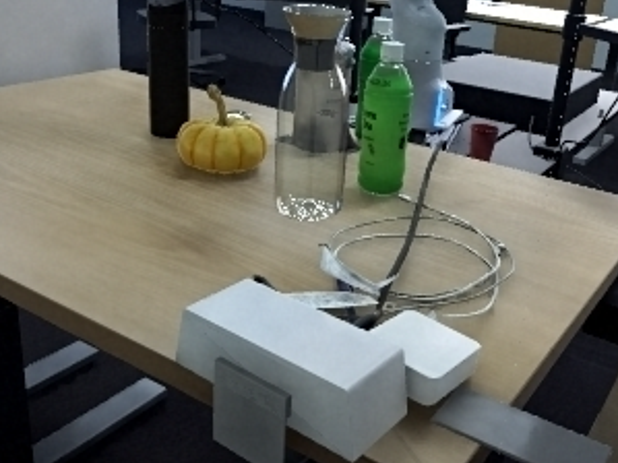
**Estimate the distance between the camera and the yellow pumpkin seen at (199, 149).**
About 1.031 m

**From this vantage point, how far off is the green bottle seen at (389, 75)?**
About 0.956 m

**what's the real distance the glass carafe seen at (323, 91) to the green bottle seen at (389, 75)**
About 0.145 m

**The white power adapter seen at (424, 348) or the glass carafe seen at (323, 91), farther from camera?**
The glass carafe

